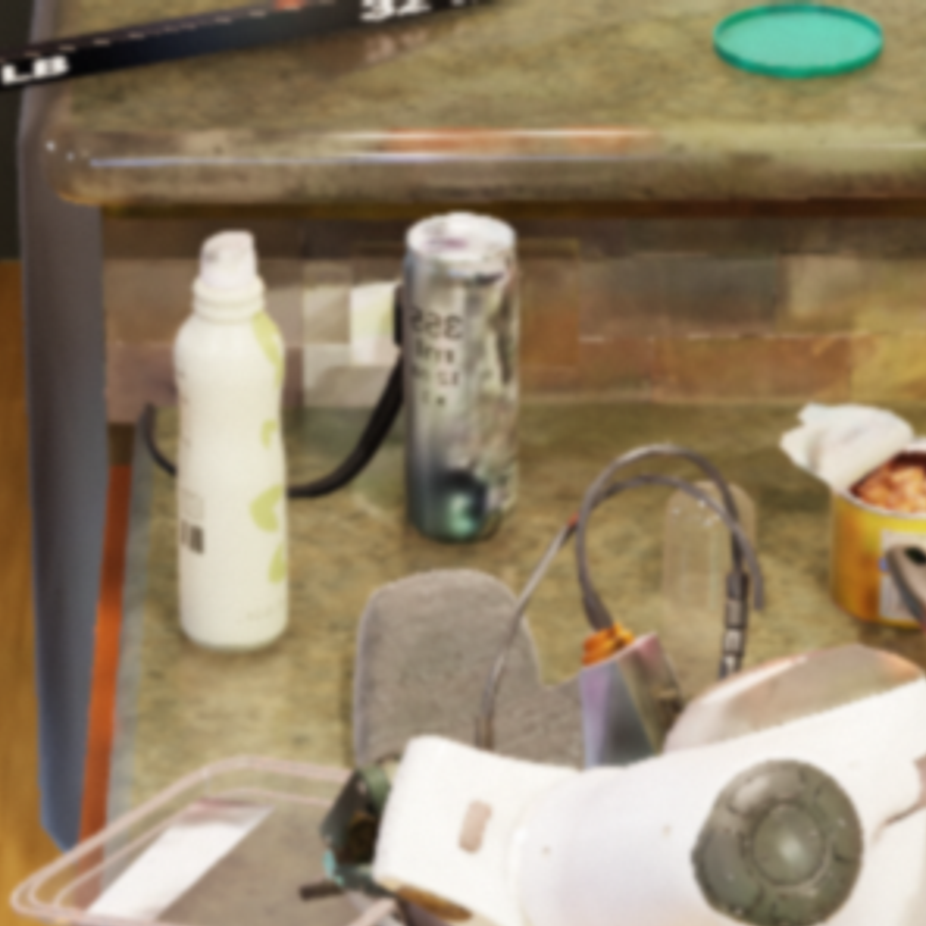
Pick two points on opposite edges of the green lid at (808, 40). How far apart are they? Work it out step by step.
Real span ≈ 8.5 cm
Endpoints: (714, 40), (882, 40)
Span in pixels = 882 - 714 = 168 px
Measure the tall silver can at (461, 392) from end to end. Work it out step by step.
Real span ≈ 16.0 cm
Endpoints: (461, 216), (461, 544)
Span in pixels = 544 - 216 = 328 px
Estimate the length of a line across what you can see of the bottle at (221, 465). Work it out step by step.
Real span ≈ 5.0 cm
Endpoints: (178, 466), (284, 465)
Span in pixels = √((284 - 178)² + (466 - 465)²) = 106 px
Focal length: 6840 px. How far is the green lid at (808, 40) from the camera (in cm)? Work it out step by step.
Distance from the camera = focal length × real span / span in pixels = 6840 × 8.5 / 168 = 346.1 cm
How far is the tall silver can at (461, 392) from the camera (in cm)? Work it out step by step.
Distance from the camera = focal length × real span / span in pixels = 6840 × 16.0 / 328 = 333.7 cm
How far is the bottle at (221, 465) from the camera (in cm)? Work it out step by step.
Distance from the camera = focal length × real span / span in pixels = 6840 × 5.0 / 106 = 322.6 cm
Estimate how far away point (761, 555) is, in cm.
333.1
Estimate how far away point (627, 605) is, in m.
3.287
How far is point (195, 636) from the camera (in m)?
3.248
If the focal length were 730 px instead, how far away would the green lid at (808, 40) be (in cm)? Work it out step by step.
Distance from the camera = focal length × real span / span in pixels = 730 × 8.5 / 168 = 36.9 cm
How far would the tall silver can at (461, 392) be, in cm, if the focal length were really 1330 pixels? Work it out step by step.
Distance from the camera = focal length × real span / span in pixels = 1330 × 16.0 / 328 = 64.9 cm
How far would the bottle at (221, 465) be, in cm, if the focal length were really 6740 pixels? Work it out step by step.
Distance from the camera = focal length × real span / span in pixels = 6740 × 5.0 / 106 = 317.9 cm
